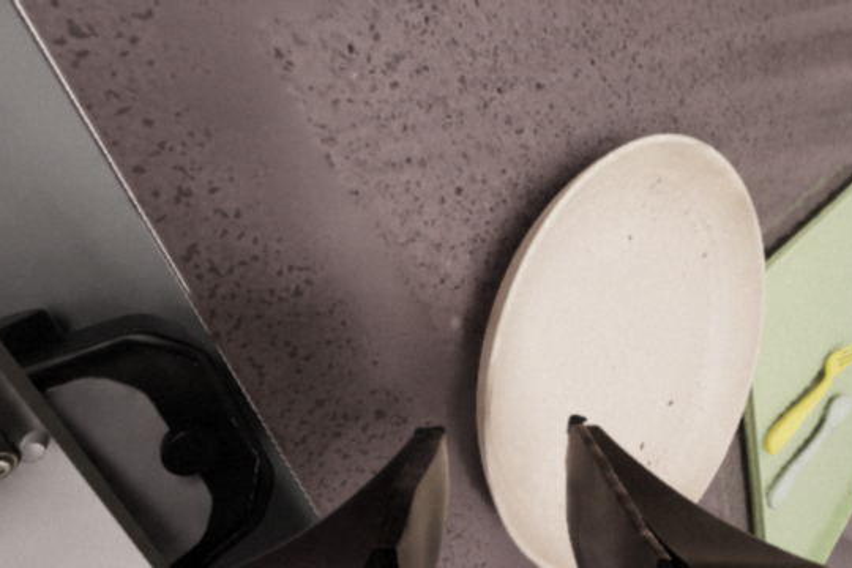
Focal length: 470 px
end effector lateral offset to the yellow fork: Right: 212 mm.
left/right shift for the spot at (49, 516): Left: 187 mm.
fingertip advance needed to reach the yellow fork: 220 mm.
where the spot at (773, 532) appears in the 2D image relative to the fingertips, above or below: Below.
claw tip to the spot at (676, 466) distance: 181 mm.
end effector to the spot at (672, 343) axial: 139 mm.
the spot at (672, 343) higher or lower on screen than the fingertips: Higher.
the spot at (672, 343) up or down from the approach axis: Down.
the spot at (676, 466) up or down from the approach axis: Down.
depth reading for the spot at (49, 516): 197 mm.
